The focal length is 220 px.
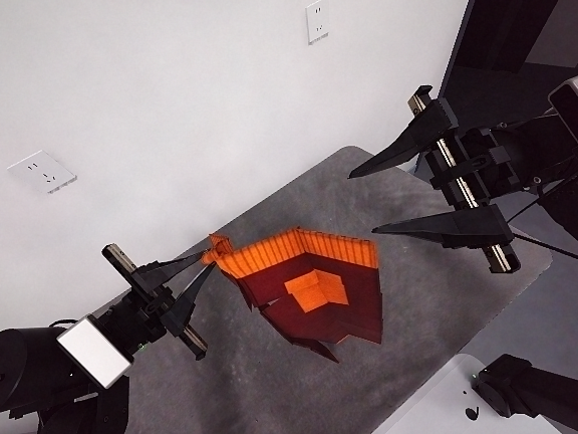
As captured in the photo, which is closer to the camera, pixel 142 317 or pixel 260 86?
pixel 142 317

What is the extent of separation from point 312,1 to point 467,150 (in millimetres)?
742

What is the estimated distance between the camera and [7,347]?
16.4 cm

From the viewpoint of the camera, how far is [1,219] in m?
0.488

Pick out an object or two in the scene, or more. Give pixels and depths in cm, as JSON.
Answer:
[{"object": "dark red garment", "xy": [337, 284], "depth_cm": 26.5}]

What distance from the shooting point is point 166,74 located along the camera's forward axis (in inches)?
21.26

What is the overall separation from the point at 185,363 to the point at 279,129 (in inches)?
33.55

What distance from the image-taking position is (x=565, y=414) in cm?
34.9

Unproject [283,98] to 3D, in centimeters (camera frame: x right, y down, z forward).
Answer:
(-2.9, -41.5, 79.0)

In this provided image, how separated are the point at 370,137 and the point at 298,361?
111.4 cm

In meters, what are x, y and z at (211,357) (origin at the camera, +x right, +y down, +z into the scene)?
(-0.241, 0.422, 0.649)

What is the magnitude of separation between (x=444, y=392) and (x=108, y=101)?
40.52 inches

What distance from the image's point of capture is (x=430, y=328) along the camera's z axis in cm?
61.8

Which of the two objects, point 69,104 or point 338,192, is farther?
point 338,192

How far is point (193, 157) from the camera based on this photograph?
0.705 meters

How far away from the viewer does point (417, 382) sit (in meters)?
0.557

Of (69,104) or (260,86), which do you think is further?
(260,86)

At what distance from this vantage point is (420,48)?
1080mm
